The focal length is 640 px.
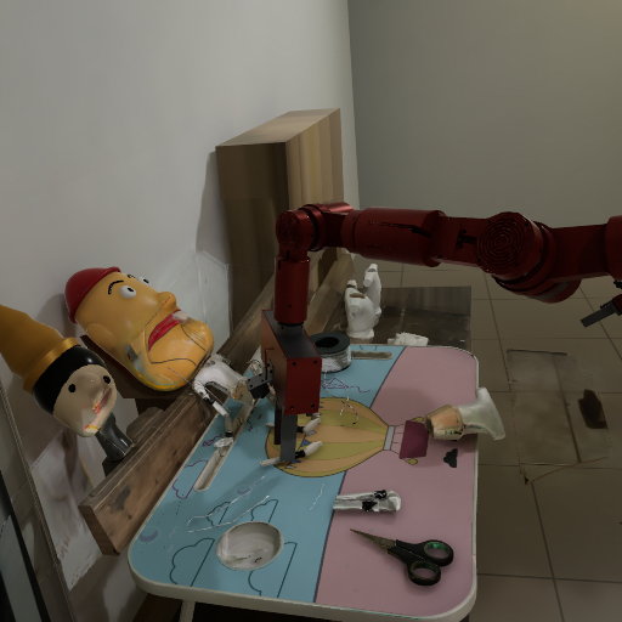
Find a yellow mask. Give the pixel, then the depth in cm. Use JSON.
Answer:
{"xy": [154, 329], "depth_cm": 101.0}

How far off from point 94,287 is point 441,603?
67.9 cm

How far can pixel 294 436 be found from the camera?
0.855m

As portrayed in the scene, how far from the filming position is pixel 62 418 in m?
0.812

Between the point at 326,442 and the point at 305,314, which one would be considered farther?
the point at 326,442

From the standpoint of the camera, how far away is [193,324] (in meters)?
1.048

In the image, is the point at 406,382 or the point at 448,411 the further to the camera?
the point at 406,382

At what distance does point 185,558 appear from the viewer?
2.424ft

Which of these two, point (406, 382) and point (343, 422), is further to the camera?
point (406, 382)

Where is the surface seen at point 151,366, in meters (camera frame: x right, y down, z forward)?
(-0.250, 0.087, 1.002)

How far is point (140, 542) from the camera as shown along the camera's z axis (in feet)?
2.524

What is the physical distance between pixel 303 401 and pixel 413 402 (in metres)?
0.292

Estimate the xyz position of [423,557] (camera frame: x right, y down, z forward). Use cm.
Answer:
(12.3, 26.8, 69.8)

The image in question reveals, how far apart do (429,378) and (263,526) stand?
0.415m

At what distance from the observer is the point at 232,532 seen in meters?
0.775

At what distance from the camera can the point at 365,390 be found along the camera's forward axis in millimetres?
1051

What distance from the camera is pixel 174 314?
104.7 cm

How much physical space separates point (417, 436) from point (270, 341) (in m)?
0.262
